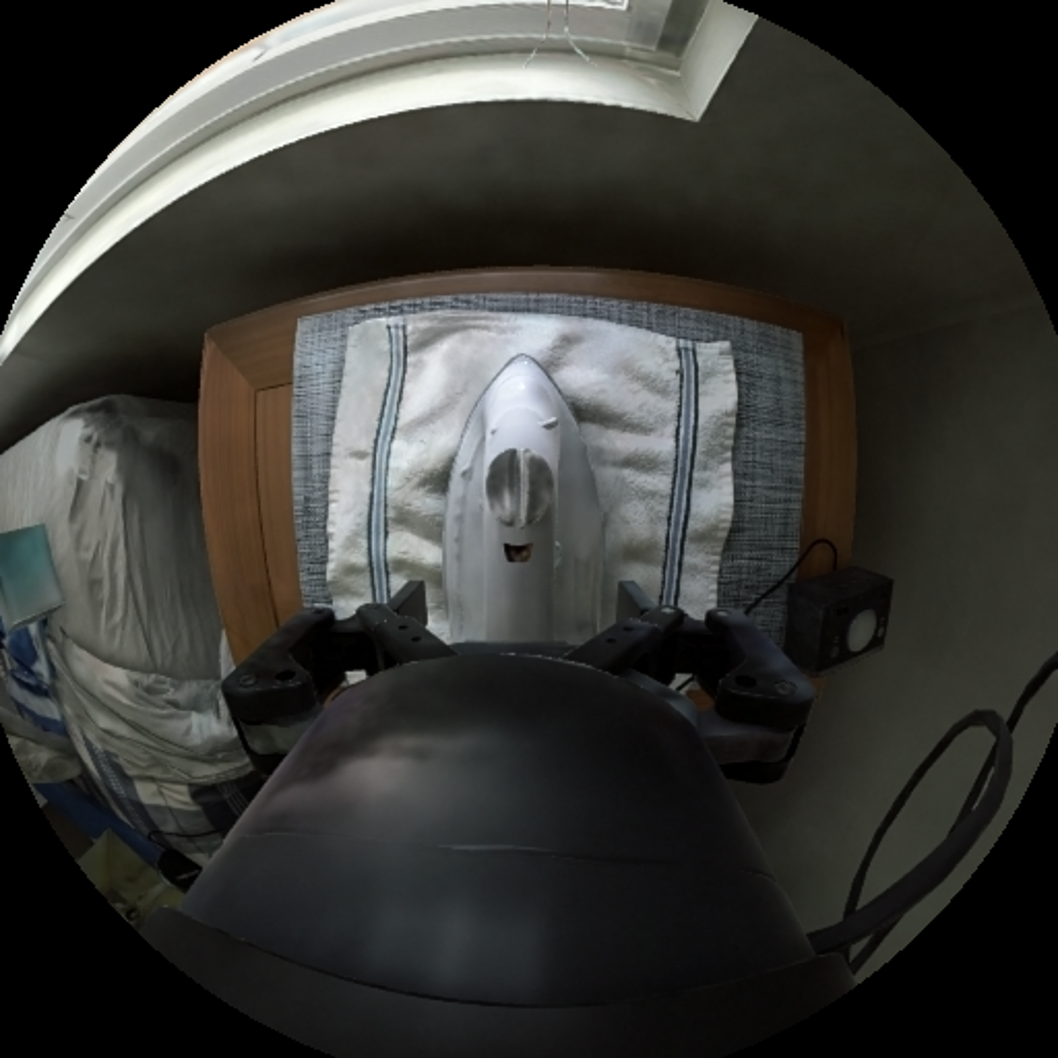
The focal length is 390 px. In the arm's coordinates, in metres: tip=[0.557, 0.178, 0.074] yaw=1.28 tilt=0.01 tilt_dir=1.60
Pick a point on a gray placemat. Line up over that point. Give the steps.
Gray placemat: pixel (744, 571)
Where the gripper would land: (522, 588)
Gap right in the picture ≈ 0.191 m
Gap up in the picture ≈ -0.023 m, ignoring height (the point only appears above the landing spot because of the viewpoint)
Picture right, in the arm's axes = (cos(yaw), sin(yaw)) = (cos(1.28), sin(1.28)) = (0.287, 0.958)
Picture up, in the arm's axes = (-sin(yaw), cos(yaw)) = (-0.958, 0.287)
Move = gap right × picture right + gap up × picture up = 0.191 × (0.287, 0.958) + (-0.023) × (-0.958, 0.287) = (0.077, 0.176) m
Goal = tip + move = (0.557, 0.178) + (0.077, 0.176) = (0.634, 0.354) m
Length of the move = √(0.077² + 0.176²) = 0.192 m
Already lined up (within 0.02 m)? 0.192 ≥ 0.02, so no
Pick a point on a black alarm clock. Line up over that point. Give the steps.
Black alarm clock: pixel (858, 623)
Where the gripper would land: (522, 588)
Gap right in the picture ≈ 0.279 m
Gap up in the picture ≈ -0.054 m
Picture right, in the arm's axes = (cos(yaw), sin(yaw)) = (cos(1.28), sin(1.28)) = (0.287, 0.958)
Picture up, in the arm's axes = (-sin(yaw), cos(yaw)) = (-0.958, 0.287)
Move = gap right × picture right + gap up × picture up = 0.279 × (0.287, 0.958) + (-0.054) × (-0.958, 0.287) = (0.132, 0.252) m
Goal = tip + move = (0.557, 0.178) + (0.132, 0.252) = (0.689, 0.430) m
Length of the move = √(0.132² + 0.252²) = 0.284 m
Already lined up (within 0.02 m)? 0.284 ≥ 0.02, so no
